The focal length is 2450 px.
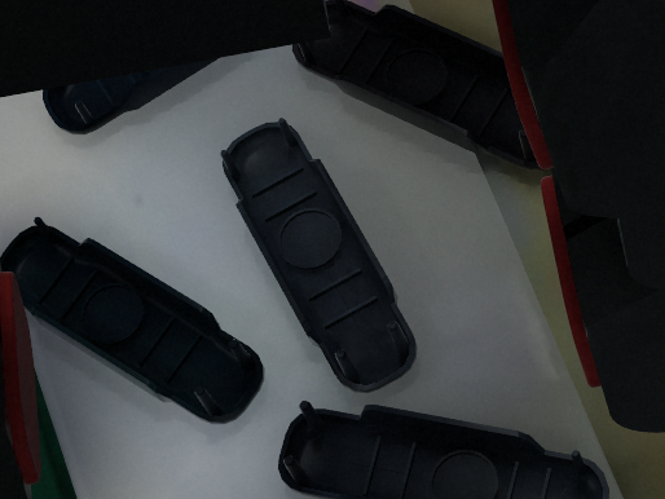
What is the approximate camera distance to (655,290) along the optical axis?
1.307 ft

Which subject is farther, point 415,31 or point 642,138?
point 415,31

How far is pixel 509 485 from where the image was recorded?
0.660 meters

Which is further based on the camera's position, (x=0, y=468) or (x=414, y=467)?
(x=414, y=467)

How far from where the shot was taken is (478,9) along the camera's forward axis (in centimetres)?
72.3

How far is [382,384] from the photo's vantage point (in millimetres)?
675

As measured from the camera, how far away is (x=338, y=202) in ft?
2.266

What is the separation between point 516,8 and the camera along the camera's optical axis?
0.347 m

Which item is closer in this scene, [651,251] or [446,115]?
[651,251]

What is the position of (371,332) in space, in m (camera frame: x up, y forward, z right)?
(-0.023, 0.686, 0.011)

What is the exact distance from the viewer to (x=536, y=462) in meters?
0.661

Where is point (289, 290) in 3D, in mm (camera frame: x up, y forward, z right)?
(-12, 694, -12)

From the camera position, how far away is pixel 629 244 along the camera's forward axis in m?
0.381

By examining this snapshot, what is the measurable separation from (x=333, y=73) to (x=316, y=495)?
0.132 meters

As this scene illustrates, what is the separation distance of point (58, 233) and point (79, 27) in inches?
17.37

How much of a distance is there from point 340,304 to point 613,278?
0.952 ft

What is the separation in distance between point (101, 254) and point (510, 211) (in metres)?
0.118
